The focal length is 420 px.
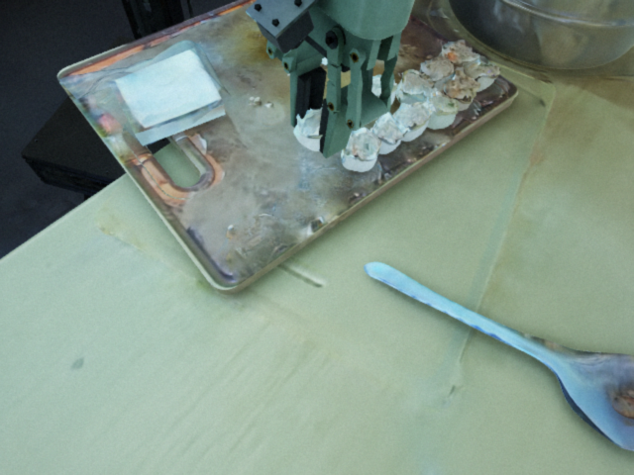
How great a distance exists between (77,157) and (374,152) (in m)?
1.14

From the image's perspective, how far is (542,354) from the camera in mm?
305

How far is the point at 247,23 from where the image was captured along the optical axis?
477 mm

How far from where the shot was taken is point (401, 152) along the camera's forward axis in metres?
0.39

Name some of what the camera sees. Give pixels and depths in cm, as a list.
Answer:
- light blue spoon [584, 382]: 30.7 cm
- dumpling [303, 127]: 33.1 cm

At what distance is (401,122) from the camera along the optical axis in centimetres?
39.0

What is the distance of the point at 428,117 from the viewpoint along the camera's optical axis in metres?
0.39

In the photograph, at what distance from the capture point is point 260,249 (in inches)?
13.14

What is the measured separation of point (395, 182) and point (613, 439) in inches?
9.69

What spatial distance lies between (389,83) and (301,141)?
0.299 feet

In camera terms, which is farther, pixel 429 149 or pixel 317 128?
pixel 429 149

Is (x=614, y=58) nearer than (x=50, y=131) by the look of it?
Yes

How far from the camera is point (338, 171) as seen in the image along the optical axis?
1.238 feet

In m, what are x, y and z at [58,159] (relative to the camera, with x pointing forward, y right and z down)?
(1.207, -0.738, -0.223)

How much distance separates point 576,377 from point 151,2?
1341 millimetres

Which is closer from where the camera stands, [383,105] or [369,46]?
[369,46]

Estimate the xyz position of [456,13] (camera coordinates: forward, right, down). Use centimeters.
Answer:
(51.0, 16.8, -27.1)

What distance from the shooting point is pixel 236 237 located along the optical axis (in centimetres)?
33.8
